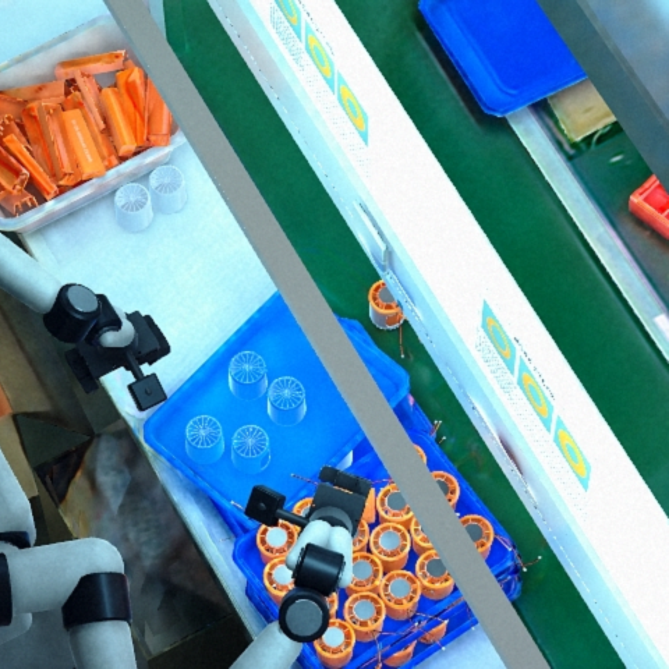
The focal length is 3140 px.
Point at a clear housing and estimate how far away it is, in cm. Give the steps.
Location: (243, 360)
Endpoints: (248, 351), (248, 401)
Size in pixels = 401 - 351 = 50 px
Physical size ≈ 7.3 cm
Distance = focal length * physical size / size in pixels = 3140 * 7.3 / 50 = 458.4 cm
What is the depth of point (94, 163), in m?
4.72
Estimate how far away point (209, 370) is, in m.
4.59
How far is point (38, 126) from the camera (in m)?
4.75
